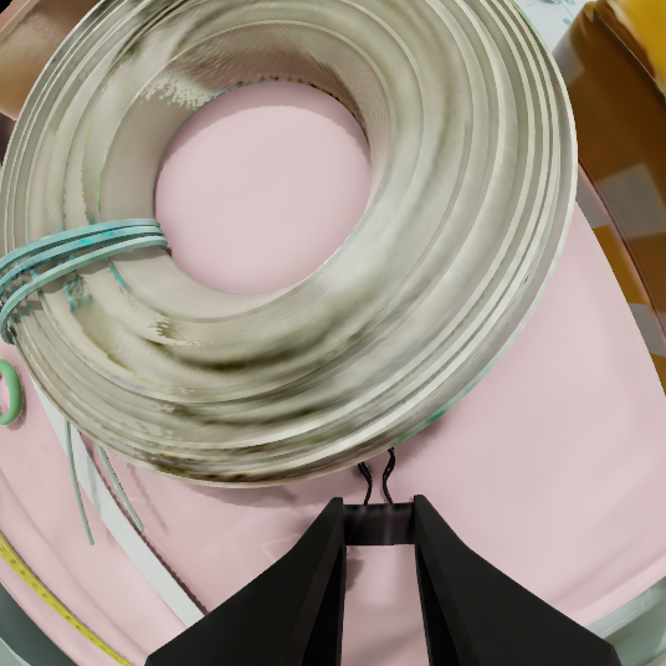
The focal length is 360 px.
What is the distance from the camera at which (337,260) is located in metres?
0.075

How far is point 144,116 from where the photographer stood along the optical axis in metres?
0.084

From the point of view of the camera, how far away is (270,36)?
0.250ft

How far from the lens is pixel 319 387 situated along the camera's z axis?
0.199 feet

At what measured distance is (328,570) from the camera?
0.068 metres

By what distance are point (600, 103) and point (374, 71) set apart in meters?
0.114

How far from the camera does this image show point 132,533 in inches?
4.49

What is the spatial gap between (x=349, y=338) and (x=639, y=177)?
15.6 cm

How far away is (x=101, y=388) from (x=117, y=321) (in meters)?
0.016

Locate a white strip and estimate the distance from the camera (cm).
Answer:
(86, 475), 11.5 cm

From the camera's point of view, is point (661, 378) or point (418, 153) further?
point (661, 378)

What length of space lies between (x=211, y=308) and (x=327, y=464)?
0.160 feet

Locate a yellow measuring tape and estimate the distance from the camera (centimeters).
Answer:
[113,656], 13.5 centimeters

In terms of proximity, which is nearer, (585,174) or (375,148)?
(375,148)

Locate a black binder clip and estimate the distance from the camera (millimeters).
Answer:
[398, 524], 93 millimeters

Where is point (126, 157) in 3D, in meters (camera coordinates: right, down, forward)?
(-0.062, -0.052, 0.086)

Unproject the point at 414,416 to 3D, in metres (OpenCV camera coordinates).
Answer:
(0.014, 0.015, 0.060)

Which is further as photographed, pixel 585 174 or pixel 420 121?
pixel 585 174

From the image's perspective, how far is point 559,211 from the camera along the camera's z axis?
0.175 feet

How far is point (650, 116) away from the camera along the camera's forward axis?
0.080m
